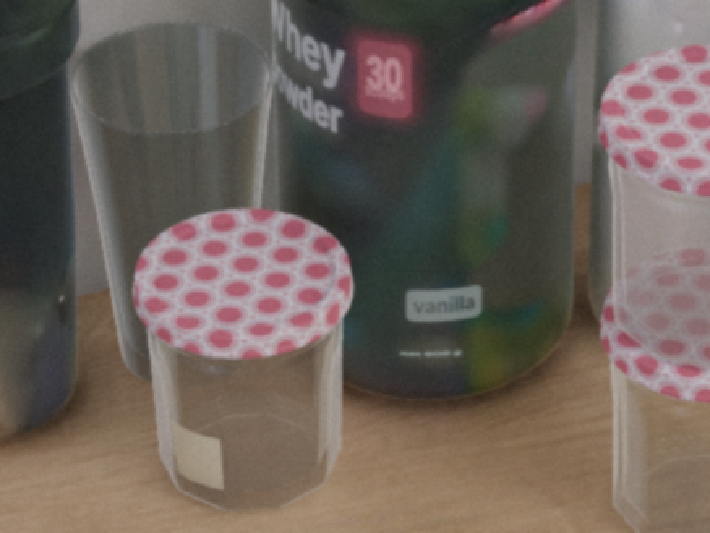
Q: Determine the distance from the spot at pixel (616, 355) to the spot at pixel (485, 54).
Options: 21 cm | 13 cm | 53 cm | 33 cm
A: 13 cm
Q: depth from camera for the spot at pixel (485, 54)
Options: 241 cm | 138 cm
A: 138 cm
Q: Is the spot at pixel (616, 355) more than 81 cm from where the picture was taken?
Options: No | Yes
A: Yes
